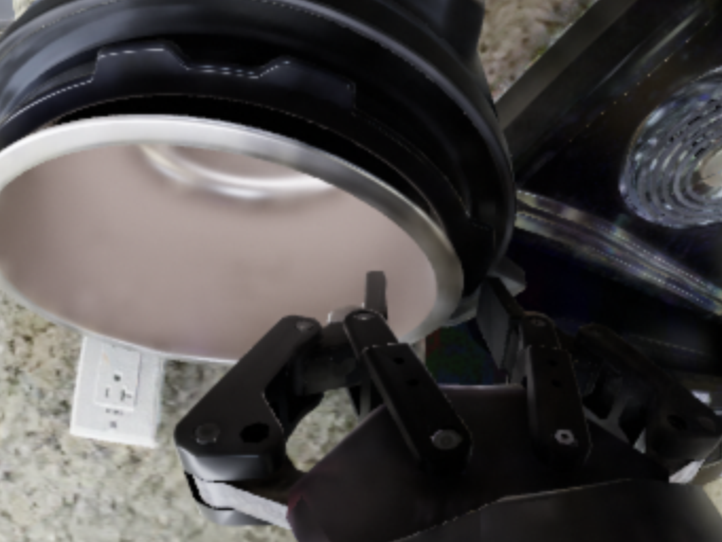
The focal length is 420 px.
From the viewpoint of this photo, the spot at pixel (553, 238) is 36.7 centimeters away.
The spot at pixel (502, 210) sits 14.5 centimeters from the camera.
The camera is separated from the spot at pixel (34, 87) by 8.2 centimeters.
